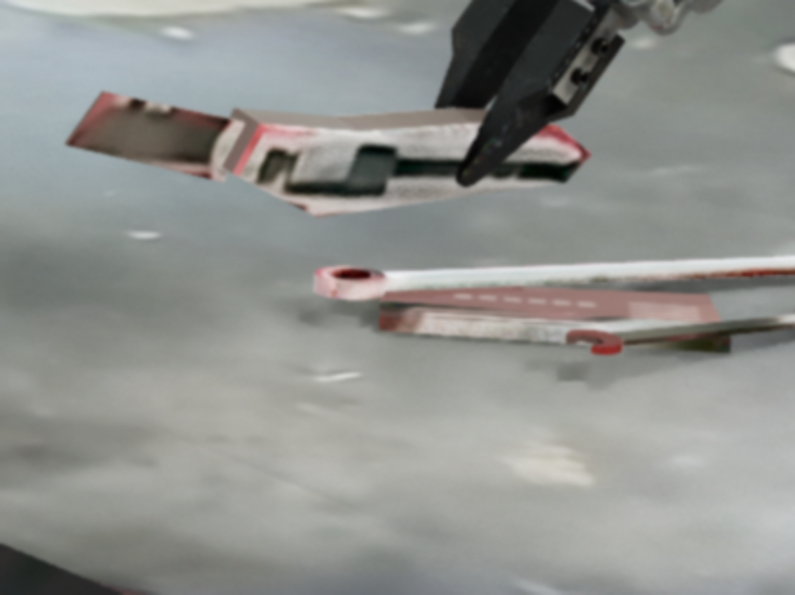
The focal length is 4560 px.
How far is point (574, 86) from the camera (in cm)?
127.3
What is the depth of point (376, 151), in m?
1.242
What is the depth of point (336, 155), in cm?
123.0
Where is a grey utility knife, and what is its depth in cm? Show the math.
Location: (168, 136)
Opposite edges: (324, 215), (329, 116)
Apparent span = sqrt((329 - 324)^2 + (215 - 116)^2) = 99 px
Actual span: about 2.7 cm
Distance from the camera = focal length * actual span / apparent span = 4560 * 2.7 / 99 = 124.4 cm
